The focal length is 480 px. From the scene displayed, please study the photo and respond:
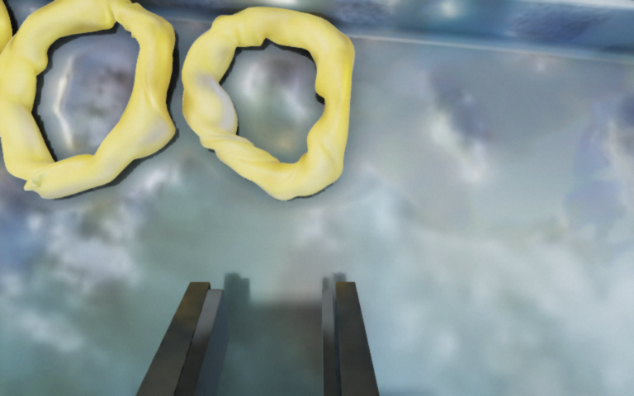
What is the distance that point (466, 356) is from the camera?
0.137 meters

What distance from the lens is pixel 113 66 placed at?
149 mm

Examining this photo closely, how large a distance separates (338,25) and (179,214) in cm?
7.4

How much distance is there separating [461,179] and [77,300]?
11.8cm

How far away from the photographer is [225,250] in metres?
0.142

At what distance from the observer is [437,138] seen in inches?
5.70

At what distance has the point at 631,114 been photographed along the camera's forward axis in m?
0.145

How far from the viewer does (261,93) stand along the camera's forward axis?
0.147 m

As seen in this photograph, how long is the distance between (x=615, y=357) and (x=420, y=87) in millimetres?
95

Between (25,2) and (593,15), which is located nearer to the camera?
(593,15)

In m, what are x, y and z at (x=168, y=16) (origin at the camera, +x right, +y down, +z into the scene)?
(-0.046, -0.056, 0.150)

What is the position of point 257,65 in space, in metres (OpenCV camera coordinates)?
(-0.018, -0.041, 0.148)

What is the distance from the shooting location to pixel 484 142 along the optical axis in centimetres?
14.4

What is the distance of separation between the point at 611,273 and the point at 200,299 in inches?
4.59

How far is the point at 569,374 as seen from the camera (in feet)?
0.448
